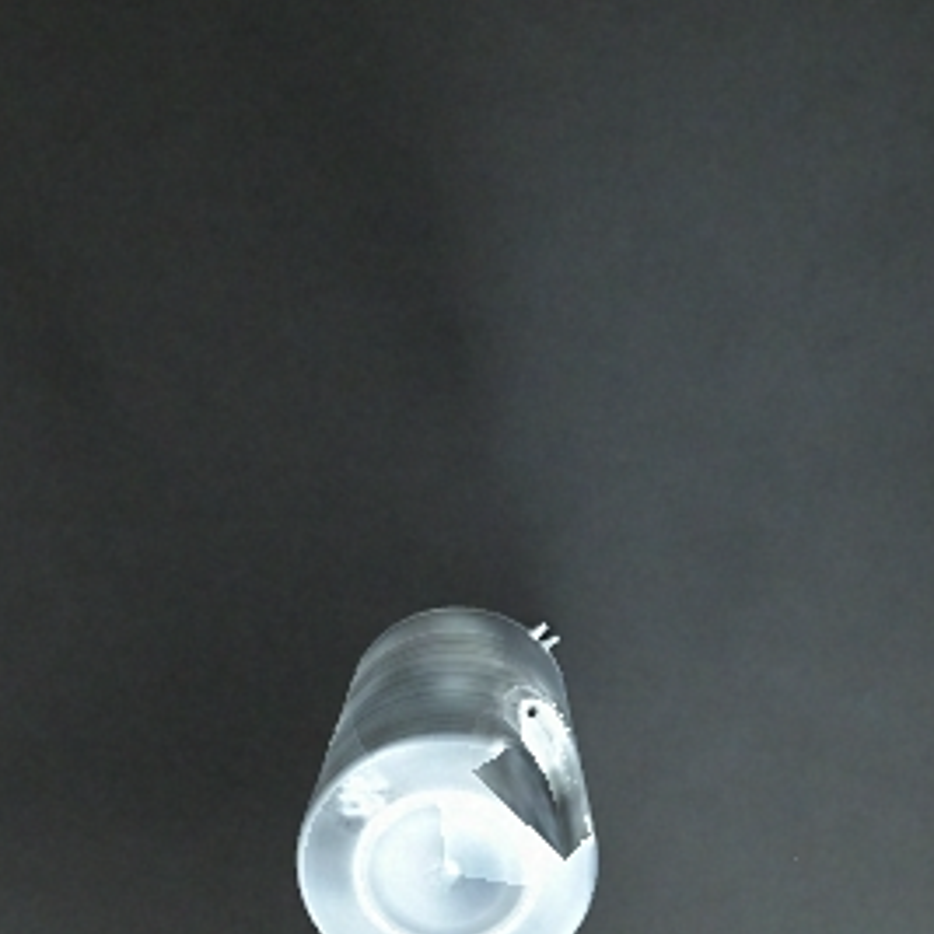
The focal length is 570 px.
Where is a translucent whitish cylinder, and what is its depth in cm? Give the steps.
Pixel: (484, 893)
Opposite edges: (312, 801), (586, 801)
Span in pixels = 586 - 312 = 274 px
Physical span ≈ 5.5 cm
Depth = focal length × physical span / span in pixels = 570 × 5.5 / 274 = 11.4 cm
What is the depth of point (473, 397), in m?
0.144
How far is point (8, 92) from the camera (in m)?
0.133
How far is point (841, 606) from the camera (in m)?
0.153
